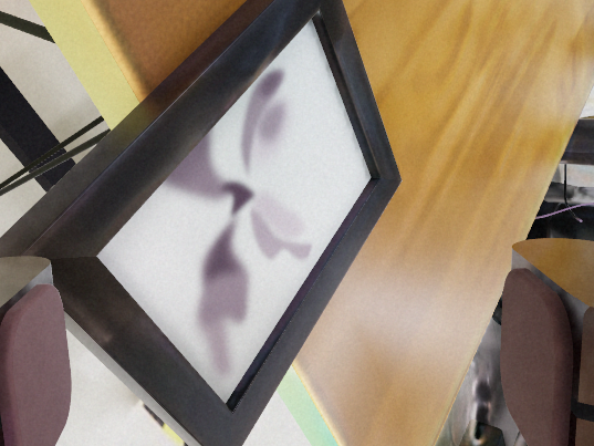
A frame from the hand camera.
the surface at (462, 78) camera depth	14.4 inches
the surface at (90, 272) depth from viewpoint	6.0 inches
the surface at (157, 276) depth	7.0 inches
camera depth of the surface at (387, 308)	12.8 inches
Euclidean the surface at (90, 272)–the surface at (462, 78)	11.3 inches
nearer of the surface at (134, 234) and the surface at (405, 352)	the surface at (134, 234)
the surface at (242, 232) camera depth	8.1 inches
